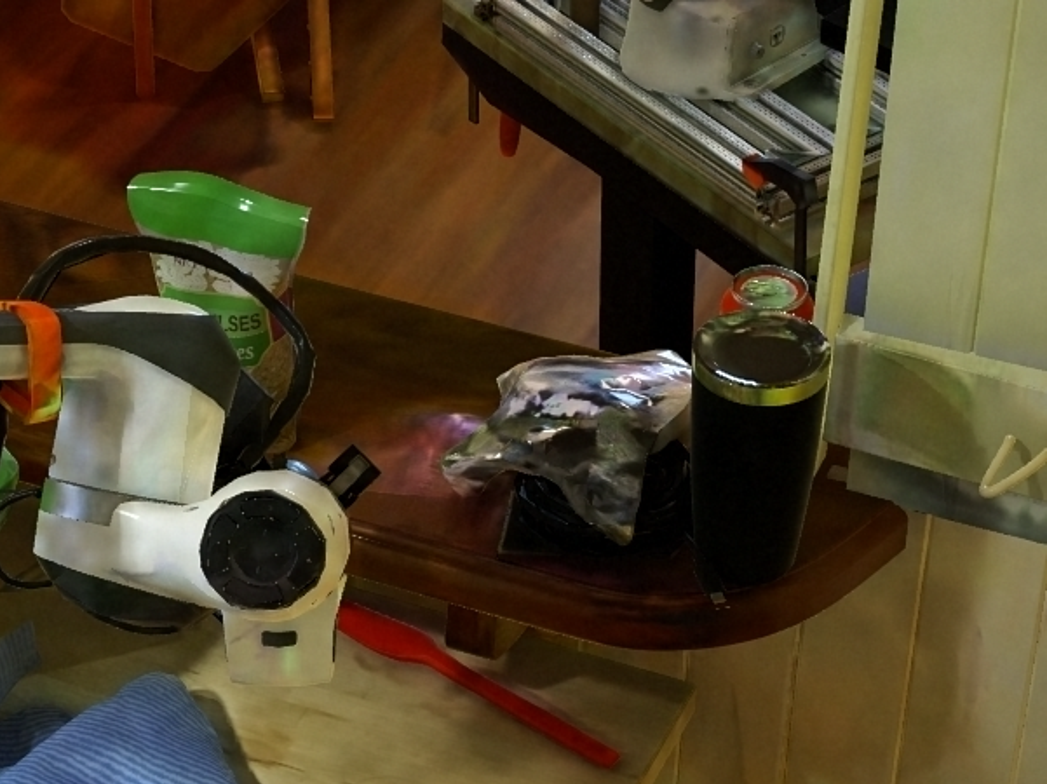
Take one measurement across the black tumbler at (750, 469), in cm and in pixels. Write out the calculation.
Real span ≈ 8.1 cm
Edges: (690, 464), (813, 475)
Apparent span = √((813 - 690)² + (475 - 464)²) = 123 px
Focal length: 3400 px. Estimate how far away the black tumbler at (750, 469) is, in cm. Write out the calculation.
Depth = focal length × real span / apparent span = 3400 × 8.1 / 123 = 223.9 cm
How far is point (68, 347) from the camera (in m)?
1.897
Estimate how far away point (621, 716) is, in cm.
240.6
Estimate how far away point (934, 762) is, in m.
2.468
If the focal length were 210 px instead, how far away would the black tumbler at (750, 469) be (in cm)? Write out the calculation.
Depth = focal length × real span / apparent span = 210 × 8.1 / 123 = 13.8 cm
